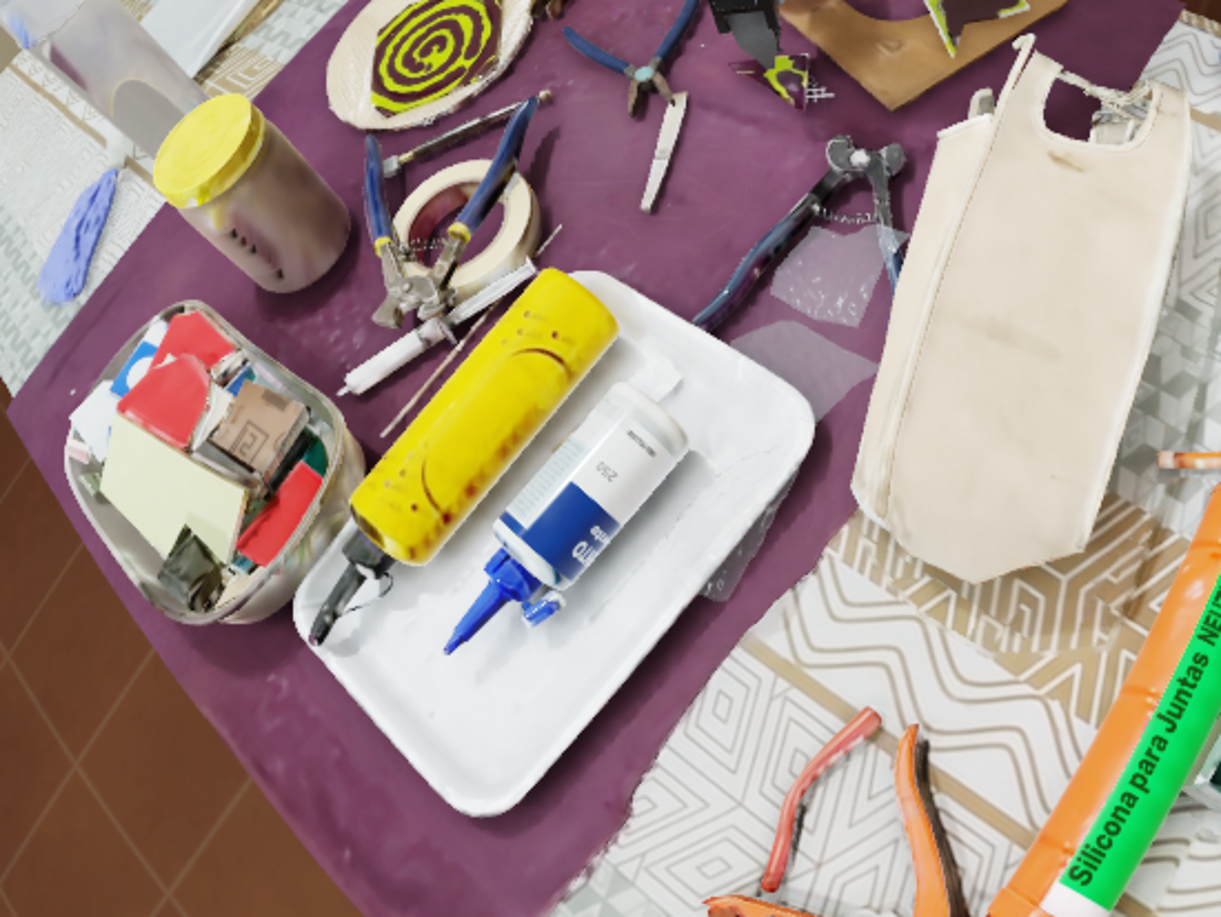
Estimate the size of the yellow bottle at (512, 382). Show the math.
True span ≈ 18.3 cm
Opposite edges: (377, 543), (589, 291)
Apparent span = √((589 - 377)² + (543 - 291)²) = 329 px
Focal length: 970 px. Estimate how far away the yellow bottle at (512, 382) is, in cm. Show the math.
Distance from the camera = focal length × true span / apparent span = 970 × 18.3 / 329 = 54.0 cm
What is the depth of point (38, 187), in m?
0.962
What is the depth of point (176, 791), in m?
1.398
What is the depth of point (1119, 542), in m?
0.434
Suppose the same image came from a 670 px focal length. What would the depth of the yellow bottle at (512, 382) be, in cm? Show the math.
Distance from the camera = focal length × true span / apparent span = 670 × 18.3 / 329 = 37.3 cm
